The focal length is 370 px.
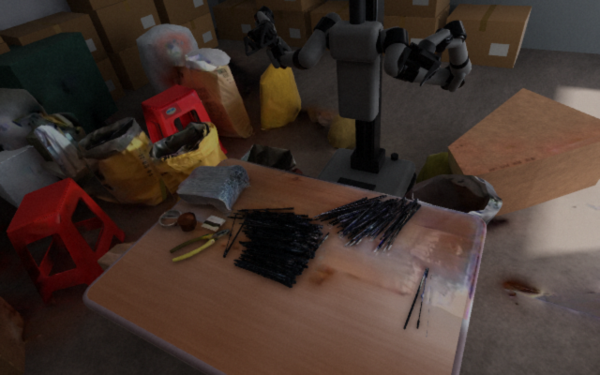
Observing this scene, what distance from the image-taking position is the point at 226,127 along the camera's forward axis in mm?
2673

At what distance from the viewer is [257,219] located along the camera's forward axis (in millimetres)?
1165

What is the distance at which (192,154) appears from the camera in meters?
1.934

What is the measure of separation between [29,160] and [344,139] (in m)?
1.997

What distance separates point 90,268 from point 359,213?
1316 mm

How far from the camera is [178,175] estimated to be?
197.4 centimetres

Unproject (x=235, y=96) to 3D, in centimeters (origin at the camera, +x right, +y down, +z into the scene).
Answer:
(-46.4, -66.1, 264.0)

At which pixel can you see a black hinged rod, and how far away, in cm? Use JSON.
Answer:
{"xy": [426, 272], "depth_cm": 96.8}

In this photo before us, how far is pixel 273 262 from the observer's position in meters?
1.039

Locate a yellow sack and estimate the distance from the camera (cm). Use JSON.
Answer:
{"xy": [122, 153], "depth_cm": 206.1}

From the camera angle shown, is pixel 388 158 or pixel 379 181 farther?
pixel 388 158

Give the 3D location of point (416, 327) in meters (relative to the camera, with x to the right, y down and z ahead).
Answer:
(0.275, 0.330, 0.859)

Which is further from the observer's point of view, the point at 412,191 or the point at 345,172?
the point at 345,172

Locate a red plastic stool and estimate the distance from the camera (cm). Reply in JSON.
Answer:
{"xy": [51, 209], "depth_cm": 153.3}

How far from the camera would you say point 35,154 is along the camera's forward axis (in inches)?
91.05

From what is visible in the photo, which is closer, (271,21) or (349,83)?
(271,21)

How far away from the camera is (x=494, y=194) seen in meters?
1.351

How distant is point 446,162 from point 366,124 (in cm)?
42.8

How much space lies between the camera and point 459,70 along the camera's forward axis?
1.336 m

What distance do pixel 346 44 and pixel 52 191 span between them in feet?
4.663
